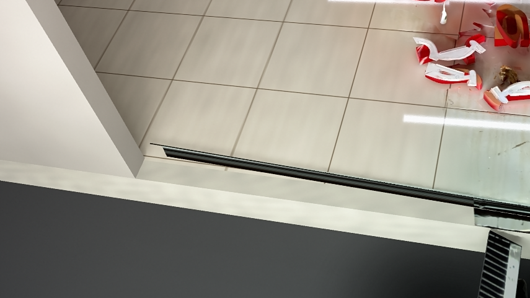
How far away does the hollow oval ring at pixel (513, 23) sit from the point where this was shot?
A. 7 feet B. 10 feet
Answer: B. 10 feet
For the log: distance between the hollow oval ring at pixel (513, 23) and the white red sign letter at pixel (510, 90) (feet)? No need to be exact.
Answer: 1 foot
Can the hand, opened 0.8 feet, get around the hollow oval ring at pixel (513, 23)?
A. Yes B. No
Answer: A. Yes
